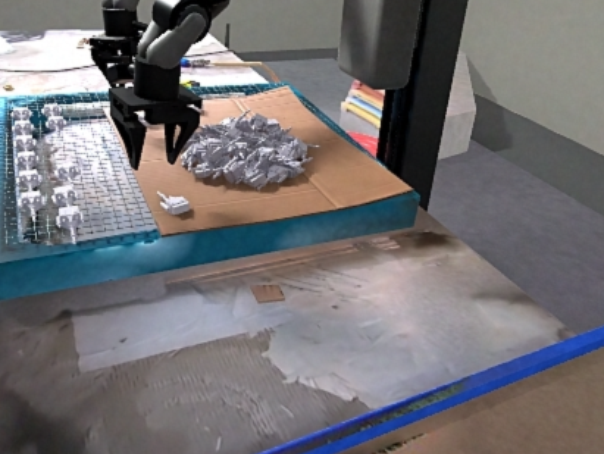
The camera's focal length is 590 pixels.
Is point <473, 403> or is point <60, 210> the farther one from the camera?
point <60, 210>
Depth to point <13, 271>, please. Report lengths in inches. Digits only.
27.9
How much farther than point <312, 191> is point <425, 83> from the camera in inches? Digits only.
14.0
